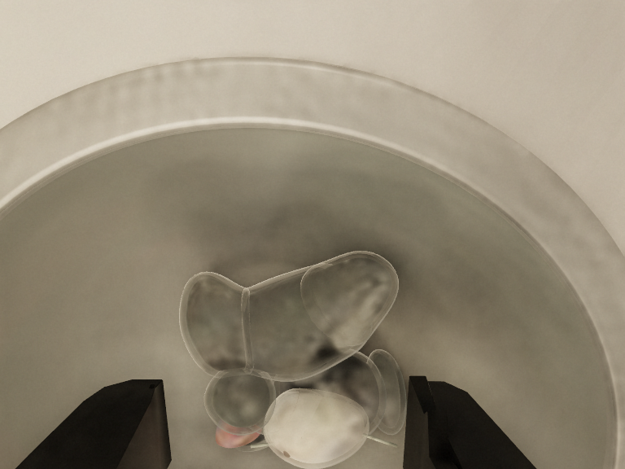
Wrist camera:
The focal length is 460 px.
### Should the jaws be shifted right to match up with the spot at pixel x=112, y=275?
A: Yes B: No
B

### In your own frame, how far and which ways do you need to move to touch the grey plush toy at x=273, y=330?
5 millimeters to the left; 13 millimeters up; 17 millimeters forward.

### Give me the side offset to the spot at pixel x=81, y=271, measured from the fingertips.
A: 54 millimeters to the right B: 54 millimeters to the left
B

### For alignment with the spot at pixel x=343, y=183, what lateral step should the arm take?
12 millimeters to the right.

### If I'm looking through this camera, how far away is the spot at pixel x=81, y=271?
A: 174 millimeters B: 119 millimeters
B

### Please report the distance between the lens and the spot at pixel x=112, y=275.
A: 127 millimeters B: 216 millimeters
A

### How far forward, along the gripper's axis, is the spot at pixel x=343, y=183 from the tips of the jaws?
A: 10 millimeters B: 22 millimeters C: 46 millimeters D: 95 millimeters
B

